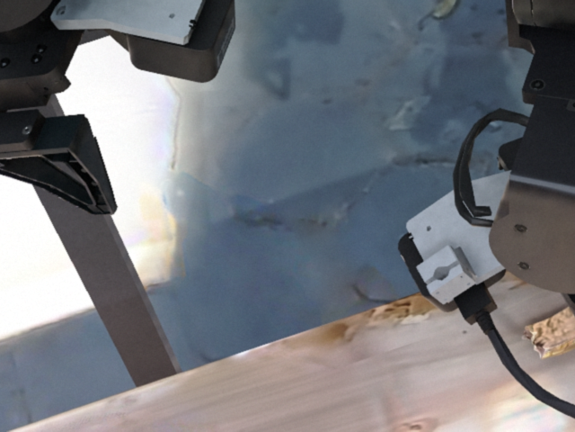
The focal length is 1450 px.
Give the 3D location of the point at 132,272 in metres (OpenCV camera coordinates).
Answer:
(-0.140, 0.051, 1.306)

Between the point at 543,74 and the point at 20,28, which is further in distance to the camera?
the point at 20,28

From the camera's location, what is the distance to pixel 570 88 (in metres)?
0.611

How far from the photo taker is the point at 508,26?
24.87 inches

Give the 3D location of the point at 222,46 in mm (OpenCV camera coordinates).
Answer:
(-30, -77, 659)

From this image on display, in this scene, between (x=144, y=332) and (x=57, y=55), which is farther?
(x=144, y=332)

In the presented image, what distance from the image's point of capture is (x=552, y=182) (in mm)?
582

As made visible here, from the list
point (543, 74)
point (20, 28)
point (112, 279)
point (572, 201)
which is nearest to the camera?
point (572, 201)

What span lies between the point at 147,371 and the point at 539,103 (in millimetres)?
852

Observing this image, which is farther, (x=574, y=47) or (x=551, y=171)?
(x=574, y=47)

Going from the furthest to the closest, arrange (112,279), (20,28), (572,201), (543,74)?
(112,279) > (20,28) > (543,74) > (572,201)

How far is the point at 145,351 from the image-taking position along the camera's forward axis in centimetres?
137.6

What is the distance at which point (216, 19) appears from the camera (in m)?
0.653

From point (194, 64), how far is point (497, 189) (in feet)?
0.575

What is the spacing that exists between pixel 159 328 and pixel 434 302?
0.693 metres

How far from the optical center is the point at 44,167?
0.713 meters

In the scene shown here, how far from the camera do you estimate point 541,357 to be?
0.809 m

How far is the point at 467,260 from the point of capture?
0.713 meters

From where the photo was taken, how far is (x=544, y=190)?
22.99 inches

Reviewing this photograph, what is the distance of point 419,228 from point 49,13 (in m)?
0.214

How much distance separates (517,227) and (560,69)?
0.233ft

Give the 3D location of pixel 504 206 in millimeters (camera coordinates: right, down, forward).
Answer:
(92, -4, 611)

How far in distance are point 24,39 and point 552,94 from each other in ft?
0.804
